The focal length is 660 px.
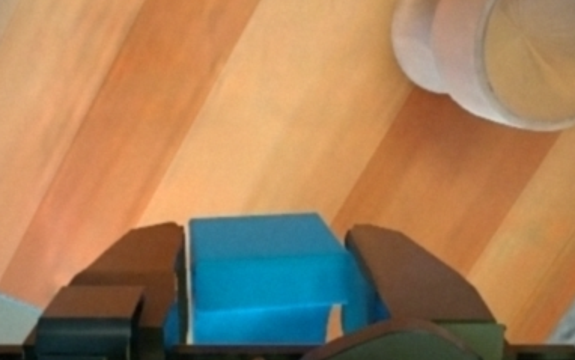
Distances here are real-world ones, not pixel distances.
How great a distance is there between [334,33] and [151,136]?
0.07 metres

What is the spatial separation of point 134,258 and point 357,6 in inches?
4.97

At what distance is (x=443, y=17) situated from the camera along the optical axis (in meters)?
0.18

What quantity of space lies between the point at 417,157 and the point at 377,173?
0.02m

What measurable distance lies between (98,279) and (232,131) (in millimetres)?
109

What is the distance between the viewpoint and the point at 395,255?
121 mm

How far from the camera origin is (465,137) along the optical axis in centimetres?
23.4

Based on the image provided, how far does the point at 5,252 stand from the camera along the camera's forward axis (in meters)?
0.20

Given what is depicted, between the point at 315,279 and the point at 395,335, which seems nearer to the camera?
the point at 395,335

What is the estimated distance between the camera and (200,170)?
8.41 inches

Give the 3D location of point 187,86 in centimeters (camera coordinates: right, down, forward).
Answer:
(-3.1, -2.9, 20.5)

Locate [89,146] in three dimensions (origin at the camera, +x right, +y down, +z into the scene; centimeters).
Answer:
(-6.2, -1.0, 20.3)

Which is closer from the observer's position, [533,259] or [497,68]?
[497,68]

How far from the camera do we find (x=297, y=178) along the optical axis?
22.3 centimetres

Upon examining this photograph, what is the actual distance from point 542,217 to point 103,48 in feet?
0.56

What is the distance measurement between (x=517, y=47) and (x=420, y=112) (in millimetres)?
48

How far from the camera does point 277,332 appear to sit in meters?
0.14

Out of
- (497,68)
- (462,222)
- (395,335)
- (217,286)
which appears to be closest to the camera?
(395,335)

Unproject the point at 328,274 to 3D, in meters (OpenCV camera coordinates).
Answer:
(0.008, 0.018, 0.124)

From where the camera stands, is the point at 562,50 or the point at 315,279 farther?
the point at 562,50

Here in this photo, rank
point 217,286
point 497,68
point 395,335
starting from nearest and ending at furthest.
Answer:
point 395,335 → point 217,286 → point 497,68

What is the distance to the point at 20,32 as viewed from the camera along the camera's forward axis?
0.619 feet

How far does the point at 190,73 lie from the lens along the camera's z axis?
0.670 ft
